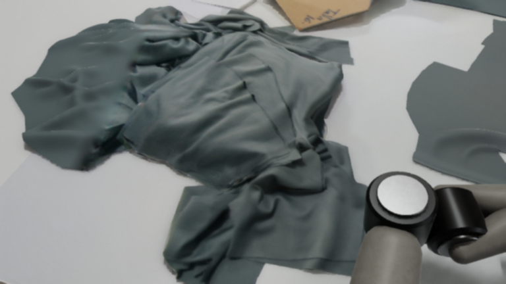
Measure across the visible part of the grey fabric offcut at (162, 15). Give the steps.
True size ~ 8.6 cm
Opposite edges: (139, 14), (184, 16)
Size in pixels = sqrt((184 - 139)**2 + (16 - 14)**2) = 45 px
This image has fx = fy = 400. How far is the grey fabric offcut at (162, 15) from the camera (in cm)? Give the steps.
Depth = focal length * true size / size in pixels = 400 * 8.6 / 45 = 76.4 cm
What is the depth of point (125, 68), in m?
0.617
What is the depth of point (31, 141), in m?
0.533
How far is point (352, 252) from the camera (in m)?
0.471
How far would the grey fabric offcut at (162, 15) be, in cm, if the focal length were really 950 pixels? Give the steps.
Depth = focal length * true size / size in pixels = 950 * 8.6 / 45 = 181.6 cm
